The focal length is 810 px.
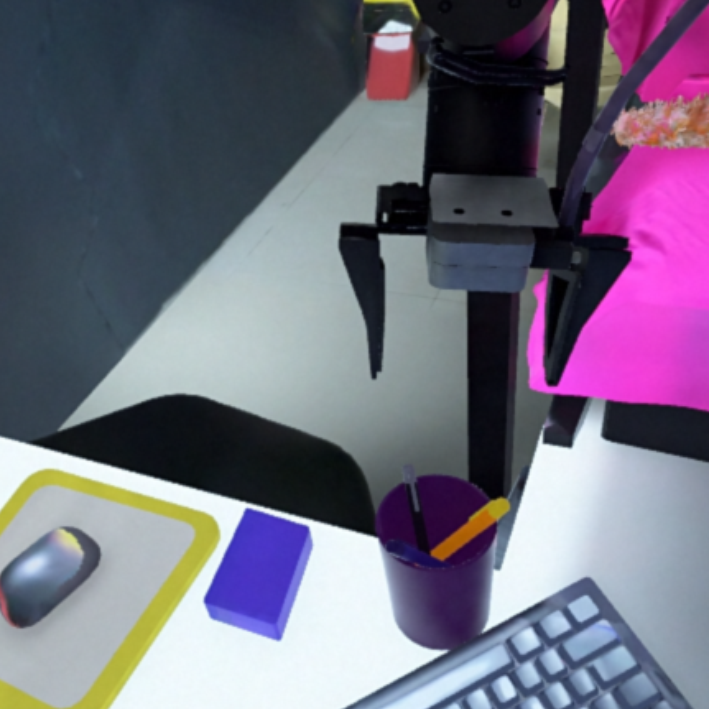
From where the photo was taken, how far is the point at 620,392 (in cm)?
63.0

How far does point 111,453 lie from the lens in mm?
1113

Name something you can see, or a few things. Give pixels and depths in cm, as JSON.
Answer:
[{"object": "computer mouse", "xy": [38, 579], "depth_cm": 61.0}]

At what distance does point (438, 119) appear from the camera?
40.5 centimetres

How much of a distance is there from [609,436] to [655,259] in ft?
0.535

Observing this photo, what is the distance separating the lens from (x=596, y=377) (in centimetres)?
62.8

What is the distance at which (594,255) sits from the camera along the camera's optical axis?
0.400 m

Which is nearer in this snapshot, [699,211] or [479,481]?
[699,211]

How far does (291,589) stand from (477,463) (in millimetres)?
672

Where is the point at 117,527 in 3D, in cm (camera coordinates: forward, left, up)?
(68.0, 20.2, -14.7)

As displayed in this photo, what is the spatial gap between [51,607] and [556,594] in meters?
0.381

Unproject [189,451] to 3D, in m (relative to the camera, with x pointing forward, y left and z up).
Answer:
(1.100, 0.226, -0.133)

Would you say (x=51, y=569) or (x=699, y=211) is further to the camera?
(x=699, y=211)

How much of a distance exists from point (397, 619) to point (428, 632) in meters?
0.030

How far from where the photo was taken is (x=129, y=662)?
584 mm

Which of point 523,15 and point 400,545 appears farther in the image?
point 400,545

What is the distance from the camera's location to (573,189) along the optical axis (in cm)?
33.9

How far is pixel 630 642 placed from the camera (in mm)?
558
